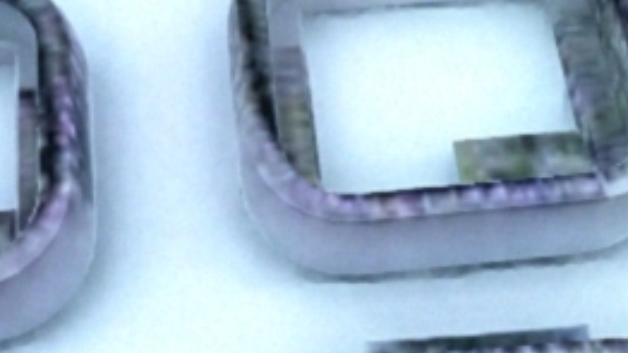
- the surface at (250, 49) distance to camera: 13.8 centimeters
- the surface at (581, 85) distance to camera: 14.6 centimeters
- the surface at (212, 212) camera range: 14.2 centimeters
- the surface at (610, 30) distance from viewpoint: 14.4 centimeters
